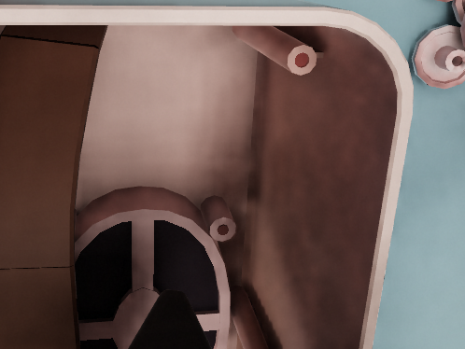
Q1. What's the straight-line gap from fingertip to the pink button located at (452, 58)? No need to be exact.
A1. 0.09 m

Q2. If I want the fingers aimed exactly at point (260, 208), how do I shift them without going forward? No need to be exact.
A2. right: 0.02 m, then up: 0.01 m

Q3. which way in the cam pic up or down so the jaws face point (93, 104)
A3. up

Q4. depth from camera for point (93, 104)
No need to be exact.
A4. 0.13 m

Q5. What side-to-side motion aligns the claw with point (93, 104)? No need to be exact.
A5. left: 0.02 m

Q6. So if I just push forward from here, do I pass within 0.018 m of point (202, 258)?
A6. yes

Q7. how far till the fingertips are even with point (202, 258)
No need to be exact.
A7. 0.02 m

